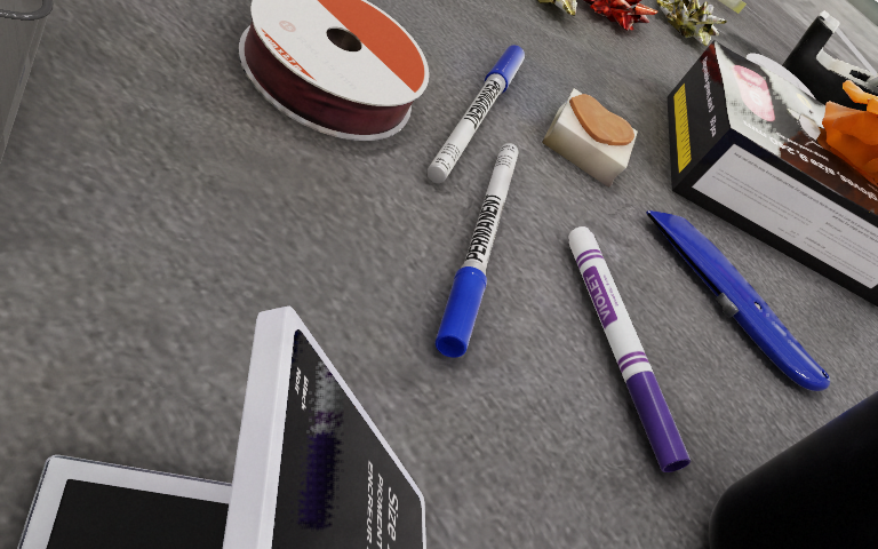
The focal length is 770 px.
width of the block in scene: 57 millimetres
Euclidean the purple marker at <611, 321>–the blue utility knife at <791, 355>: 129 millimetres
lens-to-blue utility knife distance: 437 millimetres
